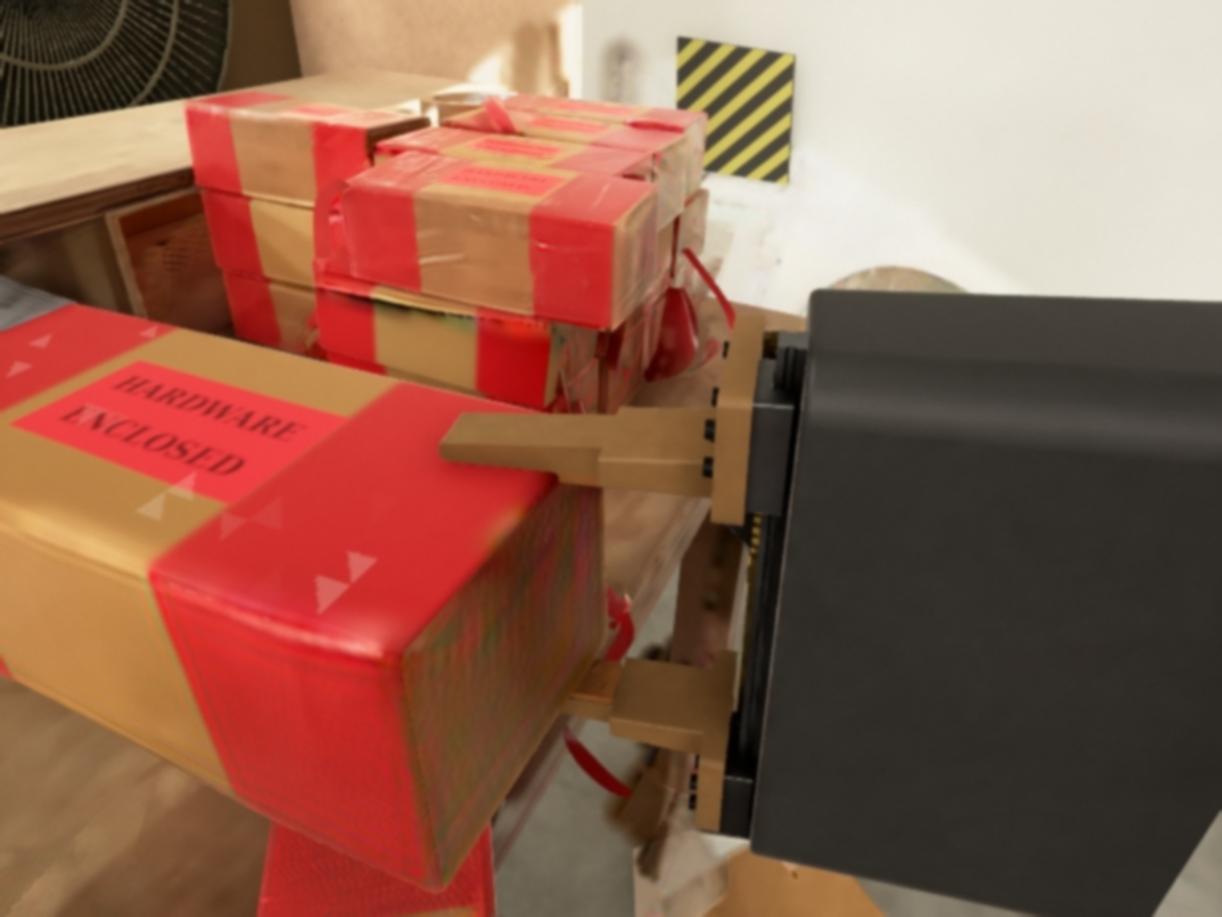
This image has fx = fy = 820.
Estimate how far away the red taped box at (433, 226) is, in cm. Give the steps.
Physical span ≈ 20.8 cm
Endpoints: (313, 208), (655, 261)
Span in pixels = √((655 − 313)² + (261 − 208)²) = 346 px
Depth = focal length × physical span / span in pixels = 820 × 20.8 / 346 = 49.3 cm
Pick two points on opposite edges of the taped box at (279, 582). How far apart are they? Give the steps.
Physical span ≈ 10.3 cm
Endpoints: (230, 797), (331, 364)
Span in pixels = √((331 − 230)² + (797 − 364)²) = 445 px
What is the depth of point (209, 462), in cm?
17.8
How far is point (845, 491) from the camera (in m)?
0.139
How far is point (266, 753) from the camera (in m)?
0.165
